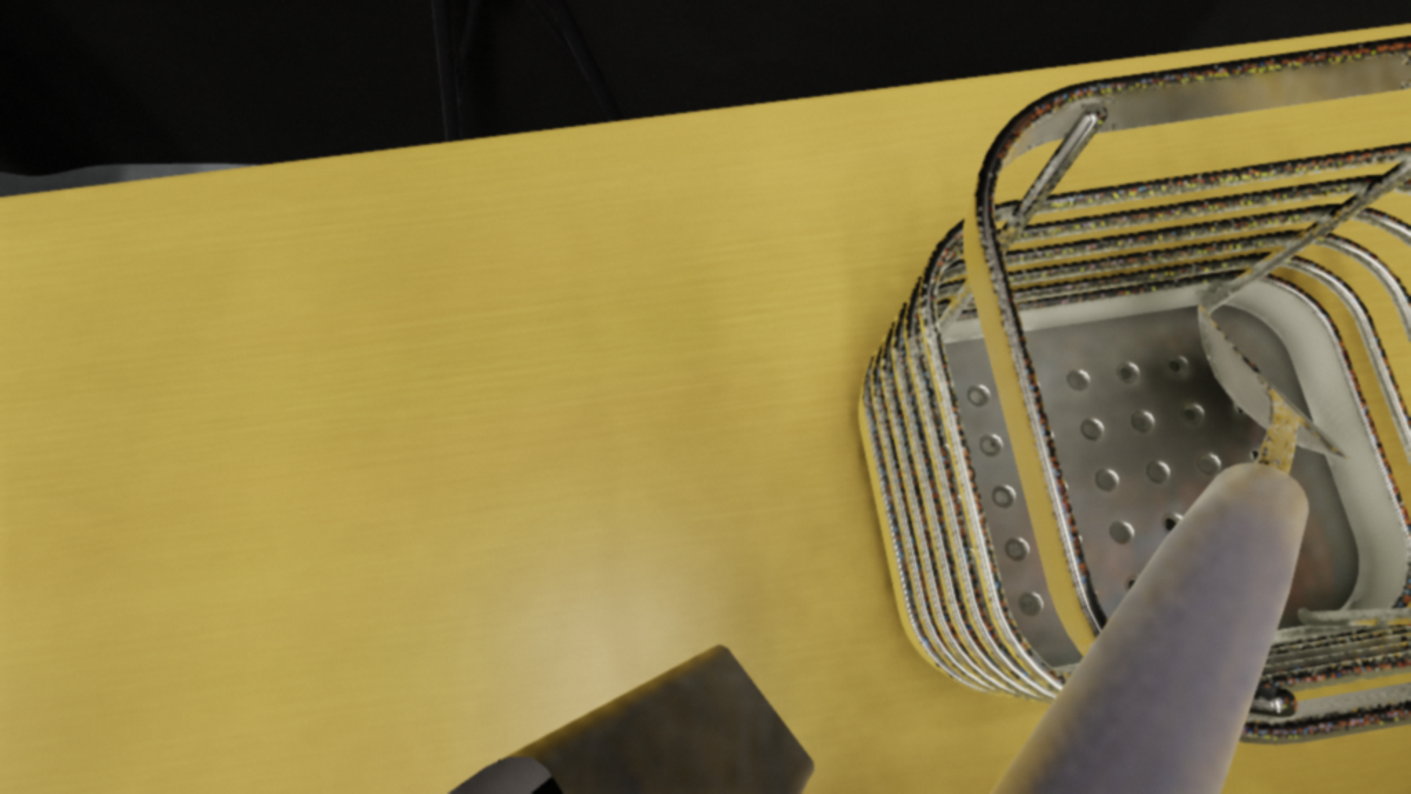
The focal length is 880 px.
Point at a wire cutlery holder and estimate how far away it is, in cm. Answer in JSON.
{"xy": [1094, 441], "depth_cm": 18.8}
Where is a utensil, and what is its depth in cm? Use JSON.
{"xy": [1136, 713], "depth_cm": 6.4}
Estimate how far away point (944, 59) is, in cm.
63.3
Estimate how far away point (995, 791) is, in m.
0.061
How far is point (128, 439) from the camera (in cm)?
20.1
